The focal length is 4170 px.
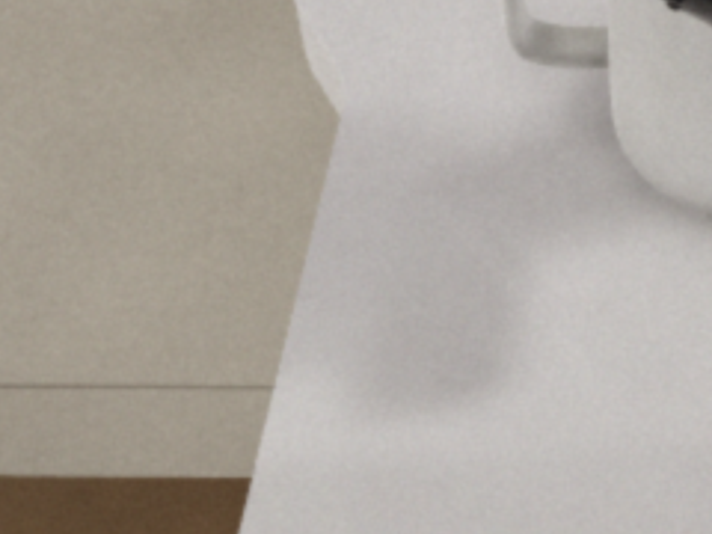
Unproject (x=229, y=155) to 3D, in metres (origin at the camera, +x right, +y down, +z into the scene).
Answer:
(-0.067, -0.060, 2.257)

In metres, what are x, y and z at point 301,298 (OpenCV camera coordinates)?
(-0.015, 0.009, 1.146)

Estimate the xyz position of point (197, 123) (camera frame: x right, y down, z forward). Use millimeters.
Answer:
(-86, -78, 2280)

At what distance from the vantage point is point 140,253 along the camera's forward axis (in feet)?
7.253

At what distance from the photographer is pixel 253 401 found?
2.119 metres

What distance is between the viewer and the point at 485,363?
1.118 metres

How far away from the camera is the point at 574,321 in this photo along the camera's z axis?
112.5cm

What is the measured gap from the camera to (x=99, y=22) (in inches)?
92.66

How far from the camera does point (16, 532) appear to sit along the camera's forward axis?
207.5 centimetres

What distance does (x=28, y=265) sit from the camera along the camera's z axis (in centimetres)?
221.6

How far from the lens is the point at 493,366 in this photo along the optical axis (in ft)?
3.664

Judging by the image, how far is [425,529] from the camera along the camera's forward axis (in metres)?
1.077
